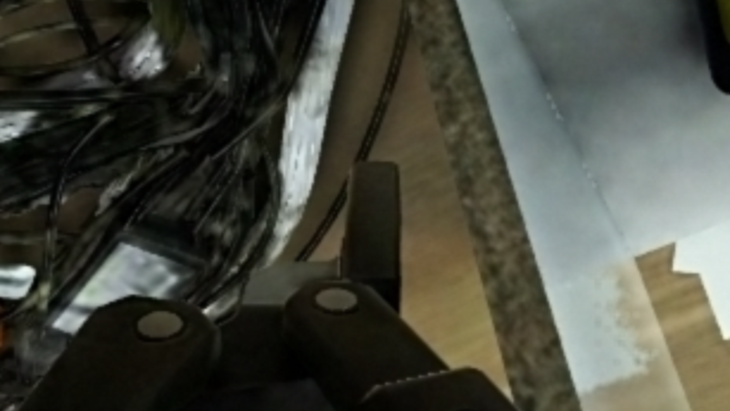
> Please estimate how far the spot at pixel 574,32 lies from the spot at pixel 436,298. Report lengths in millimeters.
197 mm
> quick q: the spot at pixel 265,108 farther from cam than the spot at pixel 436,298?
no
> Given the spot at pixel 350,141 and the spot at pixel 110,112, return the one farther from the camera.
the spot at pixel 350,141
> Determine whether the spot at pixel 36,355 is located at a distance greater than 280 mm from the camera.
yes
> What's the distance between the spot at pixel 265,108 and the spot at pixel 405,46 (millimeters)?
65 mm
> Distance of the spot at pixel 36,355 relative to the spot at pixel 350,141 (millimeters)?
191 mm
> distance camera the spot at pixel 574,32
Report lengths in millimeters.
451 mm
